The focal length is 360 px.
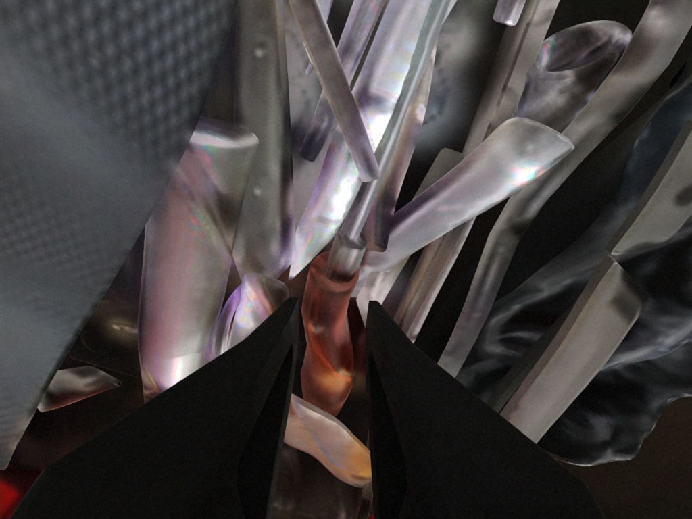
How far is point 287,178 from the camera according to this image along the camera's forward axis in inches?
4.00

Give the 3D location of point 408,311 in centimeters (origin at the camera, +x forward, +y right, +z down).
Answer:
(12.5, 2.2, 1.8)

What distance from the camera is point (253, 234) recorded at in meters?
0.102

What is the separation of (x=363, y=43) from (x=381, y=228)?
50 millimetres

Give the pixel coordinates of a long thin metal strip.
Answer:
[324, 41]

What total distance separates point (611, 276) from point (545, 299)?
0.049 m

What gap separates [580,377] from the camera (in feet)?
0.292

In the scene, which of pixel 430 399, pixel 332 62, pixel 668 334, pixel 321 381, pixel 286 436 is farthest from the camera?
pixel 286 436

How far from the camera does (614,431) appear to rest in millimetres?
135

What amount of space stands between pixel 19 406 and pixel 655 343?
0.181 m

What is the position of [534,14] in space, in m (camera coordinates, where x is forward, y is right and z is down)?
(0.076, 0.040, -0.052)

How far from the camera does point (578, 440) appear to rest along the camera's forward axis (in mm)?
140

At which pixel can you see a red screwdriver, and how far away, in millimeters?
(319, 384), 137 millimeters

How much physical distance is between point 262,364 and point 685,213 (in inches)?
3.53

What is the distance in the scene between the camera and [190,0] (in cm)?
5.6

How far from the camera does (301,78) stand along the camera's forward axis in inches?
4.33

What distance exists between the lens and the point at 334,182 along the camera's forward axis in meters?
0.095

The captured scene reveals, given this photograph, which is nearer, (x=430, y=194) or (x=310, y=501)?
(x=430, y=194)

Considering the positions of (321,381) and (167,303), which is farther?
(321,381)
